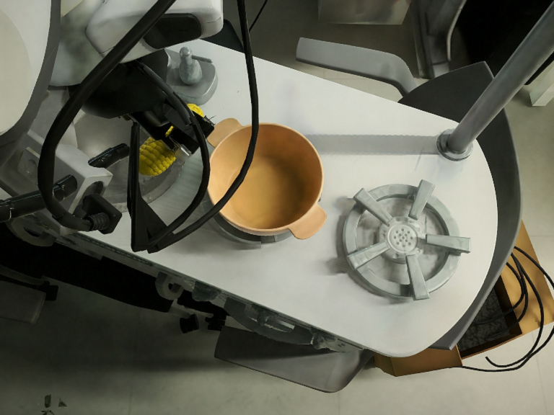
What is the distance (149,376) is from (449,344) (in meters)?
0.980

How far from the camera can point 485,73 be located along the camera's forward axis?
2.248ft

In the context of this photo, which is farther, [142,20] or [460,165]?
[460,165]

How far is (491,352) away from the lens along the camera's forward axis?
4.276 feet

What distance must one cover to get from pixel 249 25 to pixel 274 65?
4.009 ft

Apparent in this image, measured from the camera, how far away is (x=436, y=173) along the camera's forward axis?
0.522m

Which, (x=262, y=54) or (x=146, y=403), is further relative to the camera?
(x=262, y=54)

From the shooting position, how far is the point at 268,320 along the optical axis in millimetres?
785

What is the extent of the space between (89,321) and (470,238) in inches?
46.57

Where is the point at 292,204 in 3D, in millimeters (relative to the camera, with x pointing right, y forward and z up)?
(17, 471, 3)

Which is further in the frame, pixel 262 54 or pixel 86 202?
pixel 262 54

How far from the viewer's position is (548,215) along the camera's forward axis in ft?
4.741

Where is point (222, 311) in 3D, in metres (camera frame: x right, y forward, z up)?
(-0.112, 0.889, -0.215)

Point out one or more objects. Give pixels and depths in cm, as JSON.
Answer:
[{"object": "tap knob", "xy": [185, 70], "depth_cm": 52.0}, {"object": "stove", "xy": [405, 237], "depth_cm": 48.4}]

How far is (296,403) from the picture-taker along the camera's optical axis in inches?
49.25

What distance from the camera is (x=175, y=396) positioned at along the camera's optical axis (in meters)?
1.252

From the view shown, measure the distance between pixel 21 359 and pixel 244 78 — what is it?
1185 mm

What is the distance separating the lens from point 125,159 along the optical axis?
58.8 centimetres
